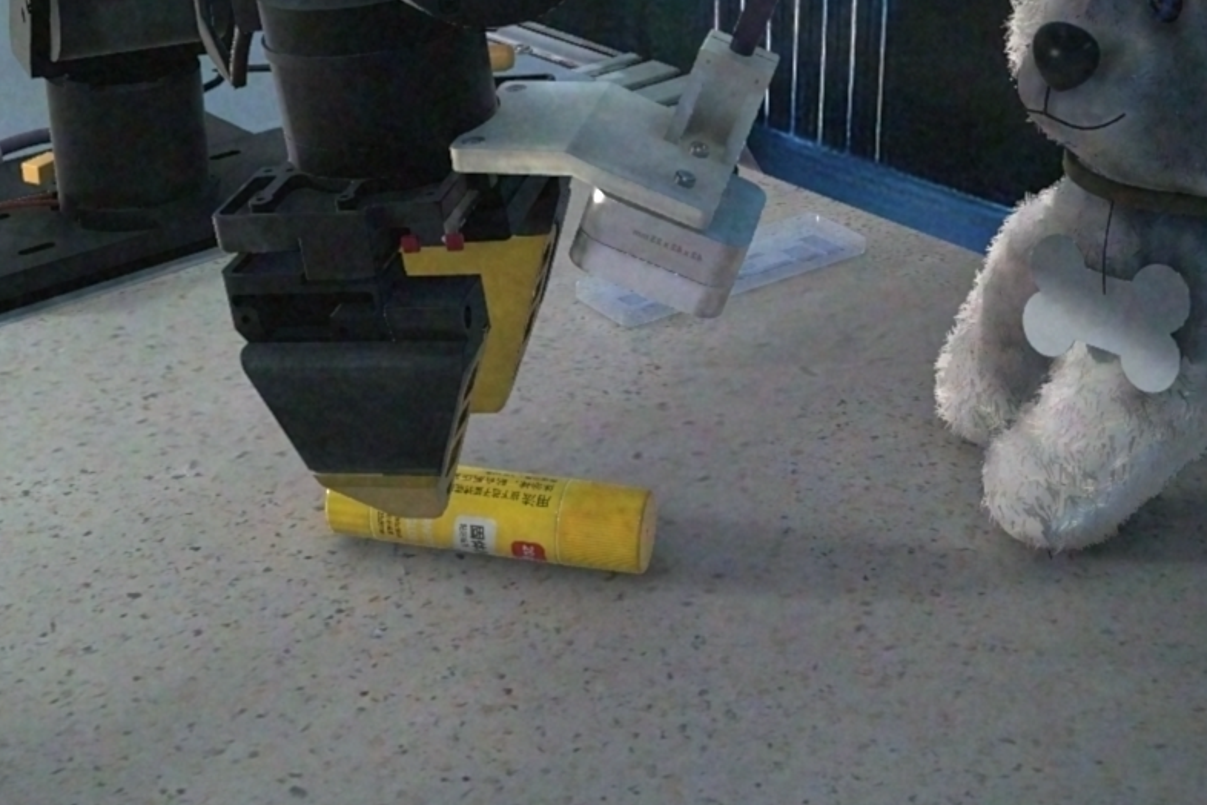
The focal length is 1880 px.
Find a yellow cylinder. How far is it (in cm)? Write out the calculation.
Location: (613, 533)
Edges: (601, 568), (611, 484)
Size in the image = √((611 − 601)² + (568 − 484)²) = 85 px
Real size ≈ 2.5 cm
Distance from the camera = focal length × real size ÷ size in the image = 1880 × 2.5 ÷ 85 = 55.3 cm
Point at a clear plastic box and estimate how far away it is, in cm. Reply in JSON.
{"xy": [793, 243], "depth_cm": 76.4}
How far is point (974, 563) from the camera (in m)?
0.563
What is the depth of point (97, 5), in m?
0.702
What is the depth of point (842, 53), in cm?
90.3
